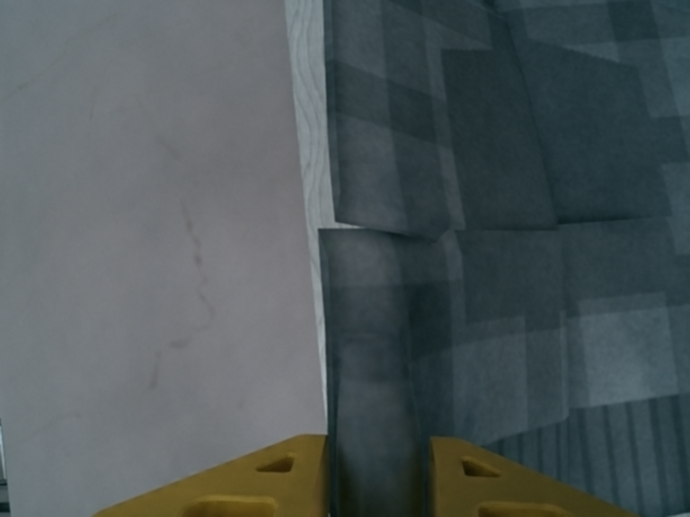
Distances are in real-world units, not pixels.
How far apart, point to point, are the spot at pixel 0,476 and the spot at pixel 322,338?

about 0.436m

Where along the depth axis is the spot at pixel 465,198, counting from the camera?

about 0.138m

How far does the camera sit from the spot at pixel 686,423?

about 0.156m

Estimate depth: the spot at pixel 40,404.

about 0.422m

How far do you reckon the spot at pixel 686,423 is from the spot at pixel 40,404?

about 0.417m

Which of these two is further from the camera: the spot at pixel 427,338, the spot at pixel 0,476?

the spot at pixel 0,476

